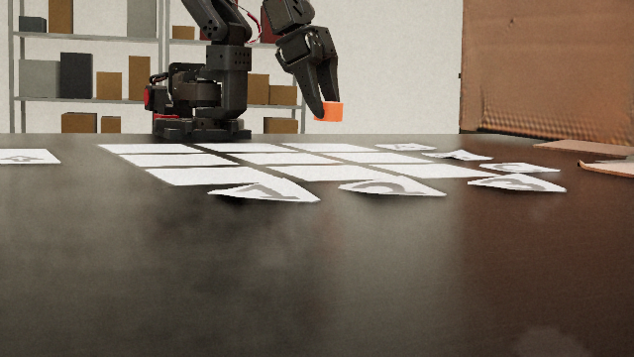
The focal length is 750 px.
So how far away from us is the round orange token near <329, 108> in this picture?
0.790 meters from the camera.
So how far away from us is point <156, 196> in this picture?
0.461 meters from the camera.
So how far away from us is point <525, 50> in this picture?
1.022 meters from the camera.
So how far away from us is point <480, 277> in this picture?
0.300 meters from the camera.
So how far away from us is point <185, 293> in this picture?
0.263 meters from the camera.
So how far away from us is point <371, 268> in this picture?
0.308 meters from the camera.
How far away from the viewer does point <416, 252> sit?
It's roughly 0.339 meters from the lens.
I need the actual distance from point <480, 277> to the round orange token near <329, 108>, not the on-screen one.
Estimated: 0.505 meters.
